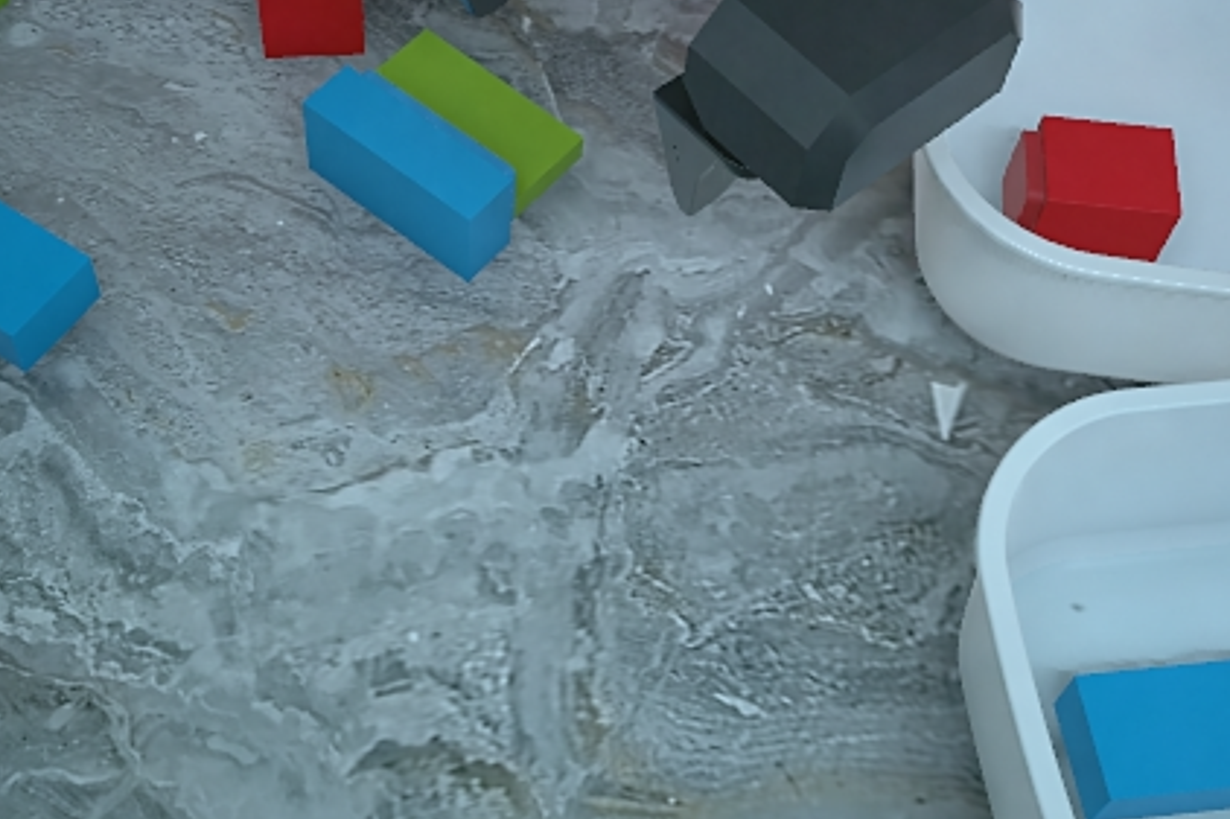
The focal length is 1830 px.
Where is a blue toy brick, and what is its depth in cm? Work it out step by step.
Location: (348, 144)
Edge pixels: (310, 96), (509, 238)
Span in pixels = sqrt((509 - 310)**2 + (238 - 96)**2) = 244 px
Physical span ~ 7.1 cm
Depth = focal length * physical span / span in pixels = 1830 * 7.1 / 244 = 53.2 cm
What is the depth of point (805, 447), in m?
0.51
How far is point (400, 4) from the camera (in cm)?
59.3
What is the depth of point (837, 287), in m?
0.54
